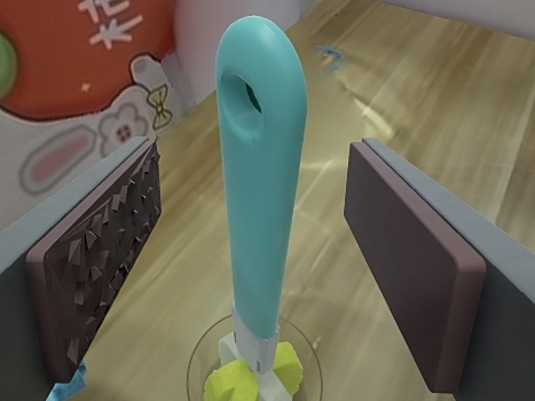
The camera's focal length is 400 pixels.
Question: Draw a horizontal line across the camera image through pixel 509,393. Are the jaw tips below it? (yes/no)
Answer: no

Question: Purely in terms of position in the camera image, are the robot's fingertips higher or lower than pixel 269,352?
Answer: higher

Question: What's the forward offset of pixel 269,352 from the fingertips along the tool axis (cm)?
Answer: 3.5 centimetres

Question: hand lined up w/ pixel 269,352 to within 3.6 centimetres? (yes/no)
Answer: no

